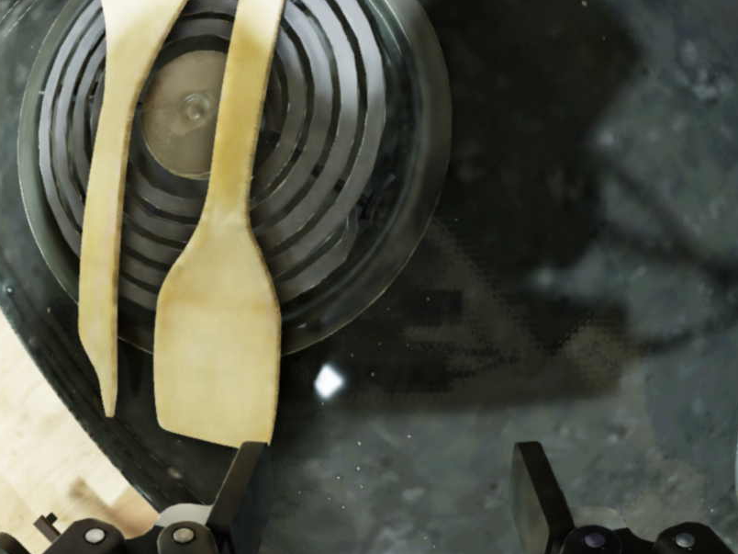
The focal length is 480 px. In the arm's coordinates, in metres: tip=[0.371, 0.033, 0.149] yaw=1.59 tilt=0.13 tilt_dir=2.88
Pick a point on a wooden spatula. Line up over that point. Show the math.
Wooden spatula: pixel (229, 364)
Going straight down, the gripper lands at: (386, 359)
Offset right in the picture ≈ -0.071 m
Offset up in the picture ≈ 0.002 m
Picture right, in the arm's axes = (cos(yaw), sin(yaw)) = (cos(1.59), sin(1.59)) = (-0.019, 1.000)
Picture up, in the arm's axes = (-sin(yaw), cos(yaw)) = (-1.000, -0.019)
Move = offset right · picture right + offset up · picture up = -0.071 · (-0.019, 1.000) + 0.002 · (-1.000, -0.019) = (-0.001, -0.071) m
Goal = tip + move = (0.371, 0.033) + (-0.001, -0.071) = (0.370, -0.038) m
Distance to move = √((-0.001)² + (-0.071)²) = 0.071 m
Lined up before moving (within 0.02 m)? 0.071 ≥ 0.02, so no
